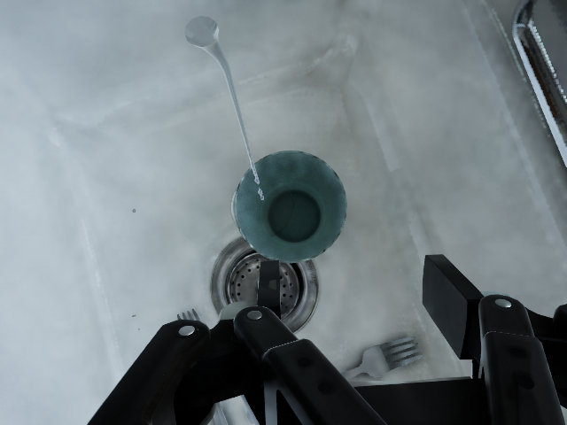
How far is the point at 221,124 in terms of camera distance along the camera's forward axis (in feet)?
1.540

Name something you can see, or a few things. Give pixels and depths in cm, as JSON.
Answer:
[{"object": "small fork", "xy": [378, 368], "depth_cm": 42.7}]

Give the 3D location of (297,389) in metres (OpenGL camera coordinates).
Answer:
(0.003, -0.035, -0.084)

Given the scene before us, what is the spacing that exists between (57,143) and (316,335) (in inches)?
13.39

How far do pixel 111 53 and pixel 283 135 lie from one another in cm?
18.6

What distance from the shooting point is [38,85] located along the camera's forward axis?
40.4 centimetres

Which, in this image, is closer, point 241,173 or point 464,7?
point 464,7

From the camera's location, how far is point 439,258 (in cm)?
15.8

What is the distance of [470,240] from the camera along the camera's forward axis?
1.191ft

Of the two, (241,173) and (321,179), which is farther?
(241,173)

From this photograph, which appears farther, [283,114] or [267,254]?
[283,114]

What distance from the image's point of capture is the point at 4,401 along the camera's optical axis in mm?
297

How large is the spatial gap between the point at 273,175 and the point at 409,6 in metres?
0.181

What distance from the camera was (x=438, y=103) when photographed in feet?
1.154

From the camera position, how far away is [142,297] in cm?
44.5

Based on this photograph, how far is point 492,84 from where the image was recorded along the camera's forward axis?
0.944 feet

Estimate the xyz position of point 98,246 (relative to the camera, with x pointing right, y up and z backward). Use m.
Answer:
(-0.194, -0.036, -0.447)

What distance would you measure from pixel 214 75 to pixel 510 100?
0.295m
